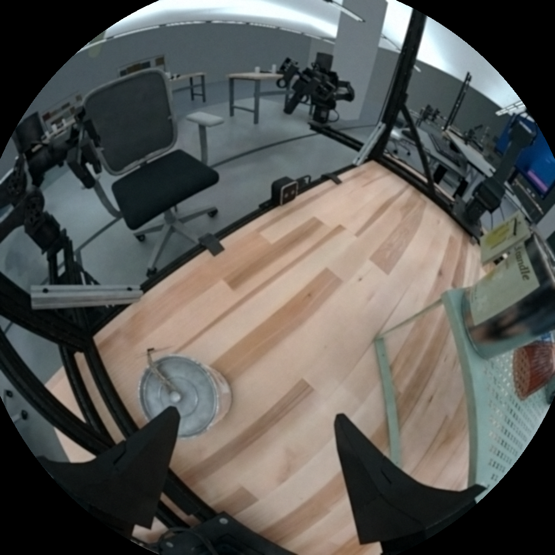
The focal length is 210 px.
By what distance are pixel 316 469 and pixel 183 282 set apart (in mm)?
319

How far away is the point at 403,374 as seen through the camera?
0.799 ft

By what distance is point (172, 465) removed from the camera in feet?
0.524

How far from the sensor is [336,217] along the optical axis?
389 mm

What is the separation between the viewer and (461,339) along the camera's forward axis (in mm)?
120

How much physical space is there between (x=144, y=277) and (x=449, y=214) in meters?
1.573

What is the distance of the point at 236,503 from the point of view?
143mm

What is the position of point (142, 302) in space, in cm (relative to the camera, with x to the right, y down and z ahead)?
(-20.5, 3.8, 26.8)

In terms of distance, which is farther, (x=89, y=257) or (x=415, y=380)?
(x=89, y=257)

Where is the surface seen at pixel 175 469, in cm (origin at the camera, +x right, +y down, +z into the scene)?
(-12.8, 24.0, 15.8)

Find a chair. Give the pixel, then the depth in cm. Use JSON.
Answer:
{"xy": [139, 122], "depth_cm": 71.0}

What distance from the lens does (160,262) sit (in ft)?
4.048

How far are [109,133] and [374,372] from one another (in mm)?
1365

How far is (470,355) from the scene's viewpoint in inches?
4.32

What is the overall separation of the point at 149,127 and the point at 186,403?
1278 mm

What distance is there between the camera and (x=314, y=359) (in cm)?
25.2

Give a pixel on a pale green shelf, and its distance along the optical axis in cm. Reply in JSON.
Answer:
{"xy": [480, 393], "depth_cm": 9.2}

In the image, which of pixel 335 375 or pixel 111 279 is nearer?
pixel 335 375

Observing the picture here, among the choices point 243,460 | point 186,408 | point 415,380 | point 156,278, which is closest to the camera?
point 186,408
